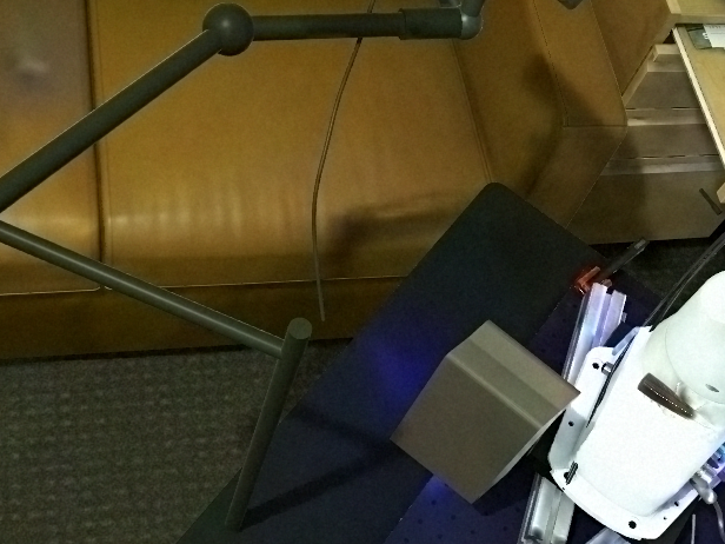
nearest pick (the box at x=496, y=415, the spot at pixel x=10, y=18) = box at x=496, y=415
camera-to-spot at pixel x=658, y=209 distance (meters) = 2.12
depth separation the spot at pixel x=308, y=412 to the spot at pixel x=139, y=34 (meters) = 0.59
further back: the spot at pixel x=217, y=181 or the spot at pixel x=396, y=424 = spot at pixel x=217, y=181
distance the spot at pixel x=10, y=18 to the box at x=496, y=415 (meters) = 1.15
distance from camera to the spot at pixel x=602, y=247 (meters) = 2.32
